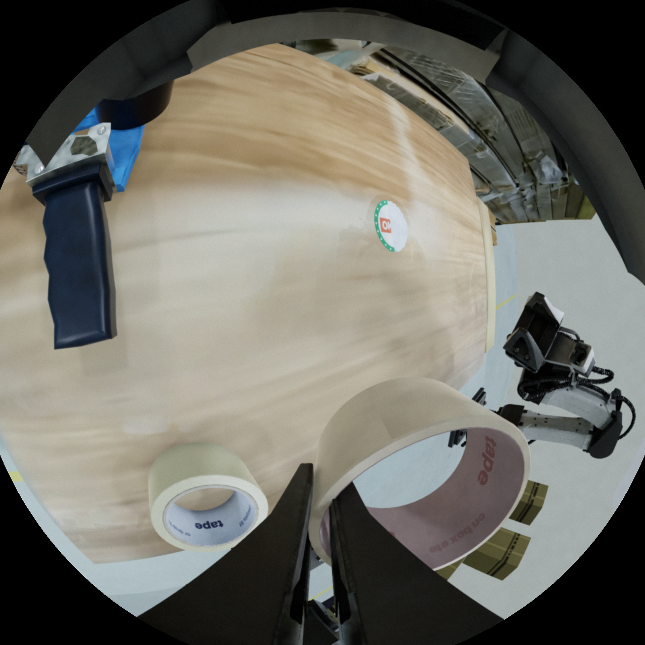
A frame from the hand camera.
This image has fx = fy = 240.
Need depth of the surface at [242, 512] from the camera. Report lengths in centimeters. 16.5 centimeters from the camera.
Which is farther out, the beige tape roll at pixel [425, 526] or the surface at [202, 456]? The surface at [202, 456] sits farther back.
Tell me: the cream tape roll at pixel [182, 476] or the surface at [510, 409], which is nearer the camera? The cream tape roll at pixel [182, 476] is closer.
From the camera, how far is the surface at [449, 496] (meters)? 0.090 meters, roughly.
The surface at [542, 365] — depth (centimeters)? It's 31.2 centimeters away.
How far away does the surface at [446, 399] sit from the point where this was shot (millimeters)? 67 millimeters or so.
